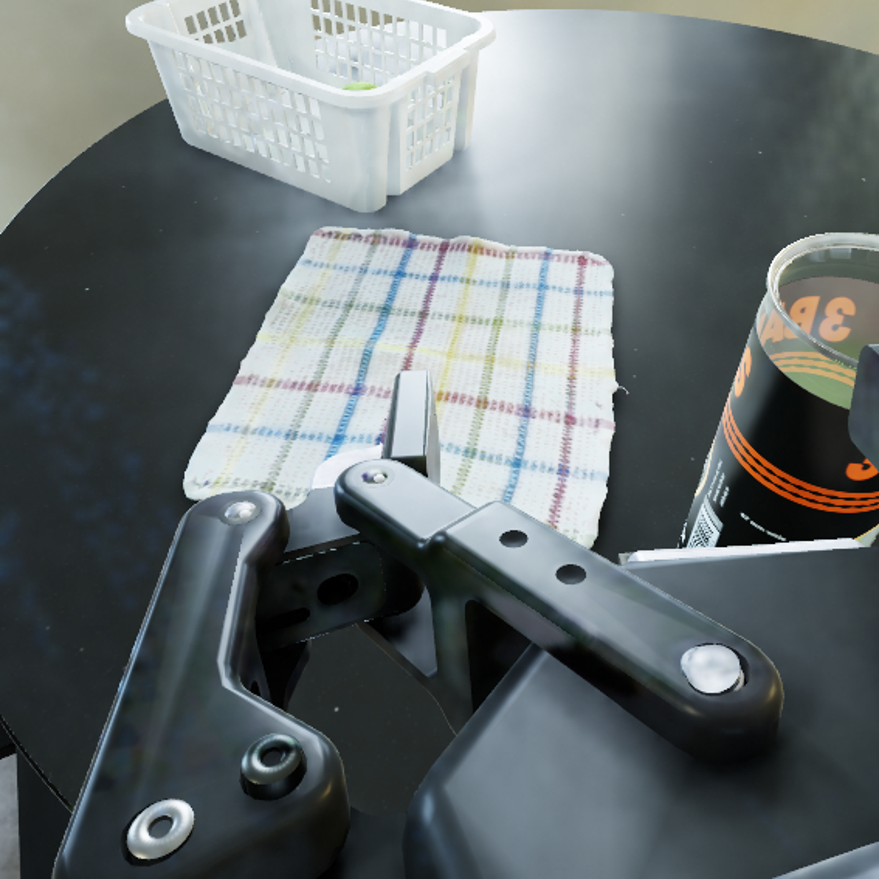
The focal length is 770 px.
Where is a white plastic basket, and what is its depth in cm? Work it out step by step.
Pixel: (354, 165)
Opposite edges: (147, 41), (472, 127)
Apparent span = √((472 - 147)² + (127 - 41)²) = 336 px
Actual span ≈ 29.0 cm
Depth = focal length × actual span / apparent span = 770 × 29.0 / 336 = 66.5 cm
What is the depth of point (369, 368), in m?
0.53
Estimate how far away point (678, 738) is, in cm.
7.0
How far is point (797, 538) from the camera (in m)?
0.30
